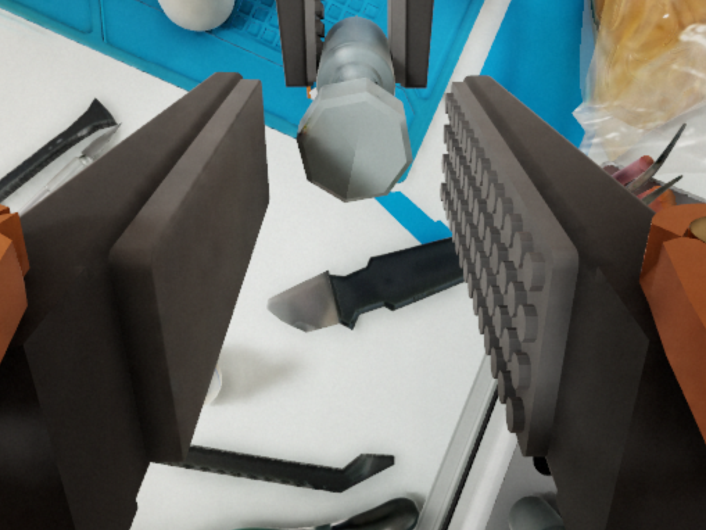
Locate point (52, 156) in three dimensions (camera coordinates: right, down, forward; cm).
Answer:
(-13.6, -4.9, 31.6)

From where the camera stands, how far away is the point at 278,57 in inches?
12.58

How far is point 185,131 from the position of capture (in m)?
0.075

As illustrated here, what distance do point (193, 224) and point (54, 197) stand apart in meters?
0.011

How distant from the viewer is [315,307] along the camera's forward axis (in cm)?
31.2

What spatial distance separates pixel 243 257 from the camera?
88 millimetres

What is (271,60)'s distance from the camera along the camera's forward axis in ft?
1.048

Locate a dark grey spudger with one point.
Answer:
[17,175]

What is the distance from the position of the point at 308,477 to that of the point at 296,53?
0.705 feet

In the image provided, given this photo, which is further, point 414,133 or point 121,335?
point 414,133

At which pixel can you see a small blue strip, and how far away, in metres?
(411, 222), 0.315 metres

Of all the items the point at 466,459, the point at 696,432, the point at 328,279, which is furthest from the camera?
the point at 328,279

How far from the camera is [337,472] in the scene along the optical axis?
304 mm

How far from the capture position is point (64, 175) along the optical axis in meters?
0.312

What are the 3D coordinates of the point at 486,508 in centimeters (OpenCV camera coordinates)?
(4.5, 8.2, 22.1)

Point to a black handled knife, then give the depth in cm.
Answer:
[372, 285], 30.9 cm

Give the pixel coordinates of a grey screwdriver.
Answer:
(350, 151)

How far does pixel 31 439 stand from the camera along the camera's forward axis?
0.040m

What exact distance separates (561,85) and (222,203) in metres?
0.280

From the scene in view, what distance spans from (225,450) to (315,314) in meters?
0.074

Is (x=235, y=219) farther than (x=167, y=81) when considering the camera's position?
No
